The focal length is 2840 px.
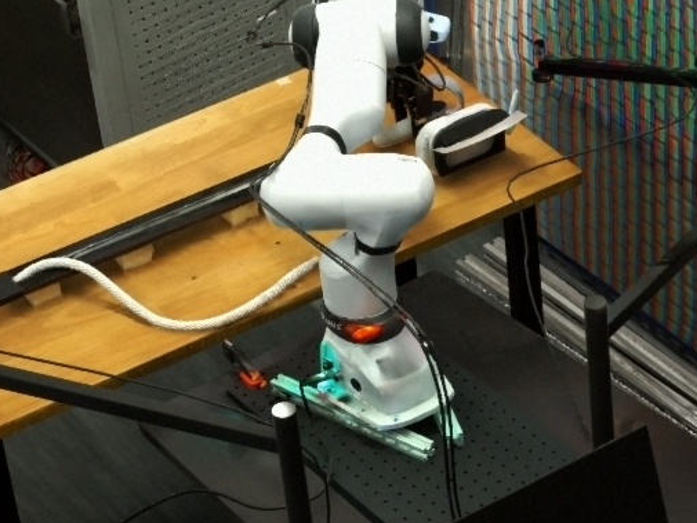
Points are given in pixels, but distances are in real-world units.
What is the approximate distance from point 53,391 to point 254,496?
1.308ft

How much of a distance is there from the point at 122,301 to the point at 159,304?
0.065m

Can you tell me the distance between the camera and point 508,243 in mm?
4971

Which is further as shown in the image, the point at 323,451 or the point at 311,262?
the point at 311,262

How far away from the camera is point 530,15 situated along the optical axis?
17.844 ft

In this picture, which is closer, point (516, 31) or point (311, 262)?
point (311, 262)

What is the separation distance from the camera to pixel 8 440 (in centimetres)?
559.8

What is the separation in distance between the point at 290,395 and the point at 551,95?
1.289 meters

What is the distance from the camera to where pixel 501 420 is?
14.186 feet

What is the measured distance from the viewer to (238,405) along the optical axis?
4.440 metres

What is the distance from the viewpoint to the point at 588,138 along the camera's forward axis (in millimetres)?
5423

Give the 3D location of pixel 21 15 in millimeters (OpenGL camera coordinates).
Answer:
(-677, 509, -5896)

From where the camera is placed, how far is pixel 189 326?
459.9cm

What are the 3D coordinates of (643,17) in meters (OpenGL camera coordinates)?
(0.533, 0.441, -5.116)

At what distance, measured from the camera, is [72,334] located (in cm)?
463.2

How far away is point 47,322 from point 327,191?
723mm

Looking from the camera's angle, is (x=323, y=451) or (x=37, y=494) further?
(x=37, y=494)
